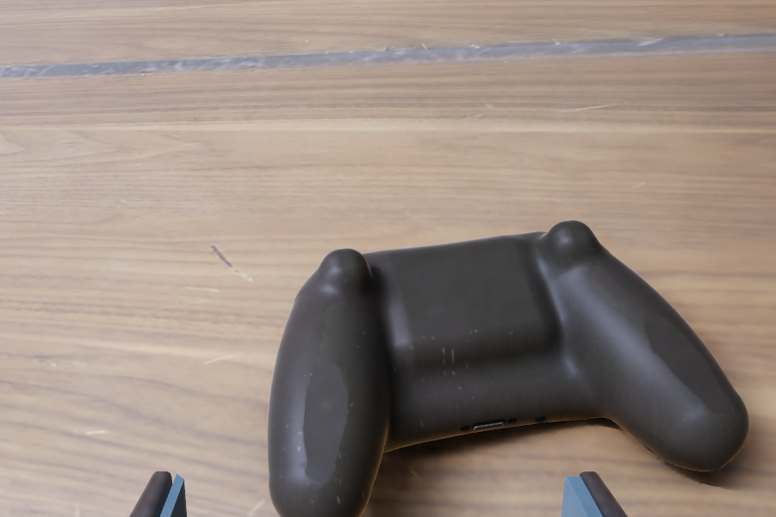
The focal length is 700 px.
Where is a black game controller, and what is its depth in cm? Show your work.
Position in the image: (493, 314)
Opposite edges: (268, 407), (693, 330)
Span in the image = √((693 − 268)² + (407 − 330)²) = 432 px
Actual span ≈ 14.7 cm
Depth = focal length × actual span ÷ span in the image = 700 × 14.7 ÷ 432 = 23.8 cm
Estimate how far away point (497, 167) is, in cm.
37.9
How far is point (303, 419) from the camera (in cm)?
21.6
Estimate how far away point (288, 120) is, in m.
0.44
